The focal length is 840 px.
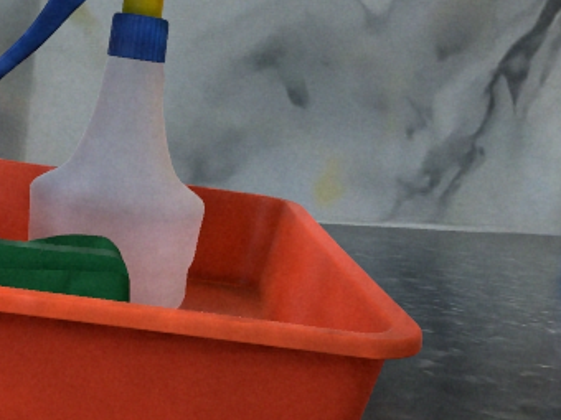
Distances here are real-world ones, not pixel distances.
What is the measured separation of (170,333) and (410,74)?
0.651m

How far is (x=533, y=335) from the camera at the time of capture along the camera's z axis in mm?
562

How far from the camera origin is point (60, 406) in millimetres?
271

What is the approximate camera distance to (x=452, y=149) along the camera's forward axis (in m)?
0.923

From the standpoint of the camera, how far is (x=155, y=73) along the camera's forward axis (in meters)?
0.440

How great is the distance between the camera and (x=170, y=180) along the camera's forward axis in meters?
0.447

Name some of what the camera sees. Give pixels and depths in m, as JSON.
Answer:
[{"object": "orange tray", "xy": [7, 369], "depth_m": 0.265}]

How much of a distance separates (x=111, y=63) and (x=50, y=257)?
0.150m

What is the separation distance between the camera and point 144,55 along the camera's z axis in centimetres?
43.4

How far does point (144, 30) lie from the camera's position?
0.431m

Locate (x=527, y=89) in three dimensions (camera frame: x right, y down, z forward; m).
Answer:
(0.268, -0.132, 0.959)

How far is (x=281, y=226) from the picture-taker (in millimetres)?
523

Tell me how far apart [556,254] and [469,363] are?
466mm

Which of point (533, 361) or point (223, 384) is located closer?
point (223, 384)

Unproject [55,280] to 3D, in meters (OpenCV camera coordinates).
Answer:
(-0.084, 0.026, 0.306)

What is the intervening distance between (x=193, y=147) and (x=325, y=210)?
164 millimetres

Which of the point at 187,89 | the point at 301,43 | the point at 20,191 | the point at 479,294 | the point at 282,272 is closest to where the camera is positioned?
the point at 282,272

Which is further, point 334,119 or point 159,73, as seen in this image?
point 334,119
